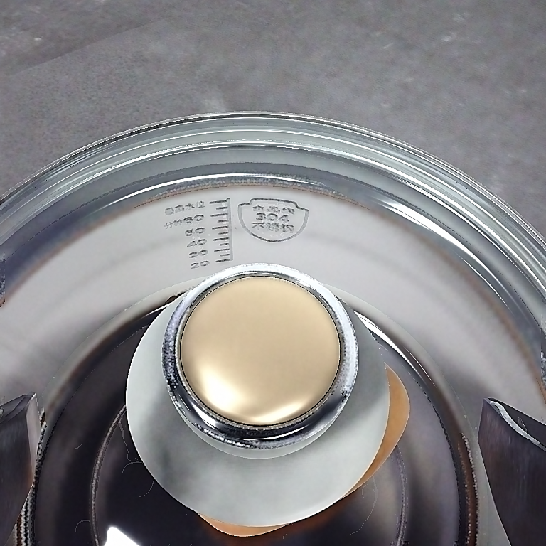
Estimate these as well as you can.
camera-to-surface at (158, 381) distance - 17 cm
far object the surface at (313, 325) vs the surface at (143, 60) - The surface at (143, 60)
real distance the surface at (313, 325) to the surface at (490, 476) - 5 cm
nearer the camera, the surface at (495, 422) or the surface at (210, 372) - The surface at (495, 422)
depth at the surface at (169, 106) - 44 cm
